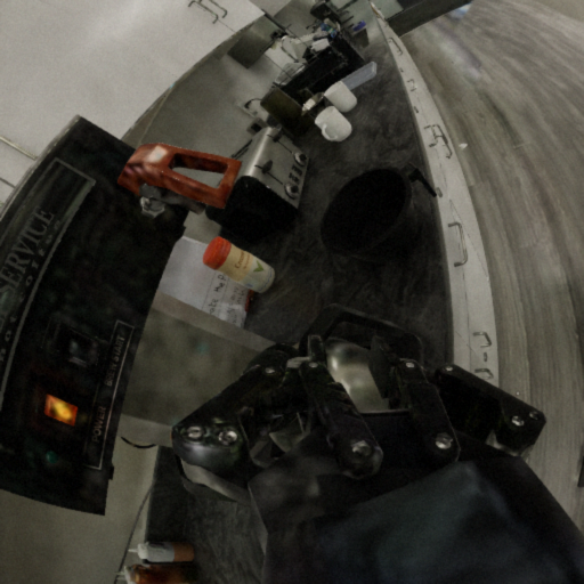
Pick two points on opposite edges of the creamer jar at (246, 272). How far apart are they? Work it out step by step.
Actual size ≈ 7.5 cm
Edge pixels: (240, 283), (256, 256)
Size in pixels = √((256 - 240)² + (283 - 256)²) = 31 px
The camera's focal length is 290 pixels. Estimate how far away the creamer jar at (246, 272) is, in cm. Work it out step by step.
Distance = focal length × actual size / size in pixels = 290 × 7.5 / 31 = 70.2 cm
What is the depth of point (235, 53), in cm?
106.0
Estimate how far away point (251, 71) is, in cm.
116.6
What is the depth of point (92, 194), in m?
0.134
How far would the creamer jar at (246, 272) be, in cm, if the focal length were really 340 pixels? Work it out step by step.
Distance = focal length × actual size / size in pixels = 340 × 7.5 / 31 = 82.3 cm
